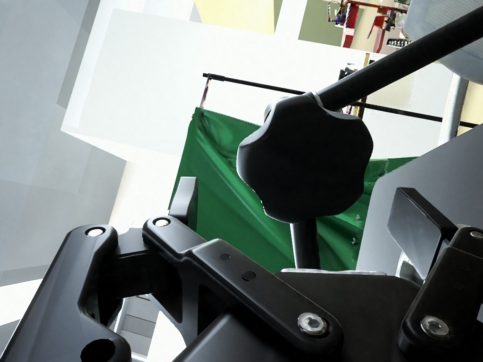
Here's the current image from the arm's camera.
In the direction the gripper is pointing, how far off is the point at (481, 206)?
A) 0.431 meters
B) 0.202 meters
B
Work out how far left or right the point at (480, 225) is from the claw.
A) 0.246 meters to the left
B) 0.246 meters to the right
B
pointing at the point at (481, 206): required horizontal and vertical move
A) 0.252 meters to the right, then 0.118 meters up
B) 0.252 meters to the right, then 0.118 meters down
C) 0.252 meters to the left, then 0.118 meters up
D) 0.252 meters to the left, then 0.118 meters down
B
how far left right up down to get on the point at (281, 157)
0.001 meters to the left, then 0.008 meters up.
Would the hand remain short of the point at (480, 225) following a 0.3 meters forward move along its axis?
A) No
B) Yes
A
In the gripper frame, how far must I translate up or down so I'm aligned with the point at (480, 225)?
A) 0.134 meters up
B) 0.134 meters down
B
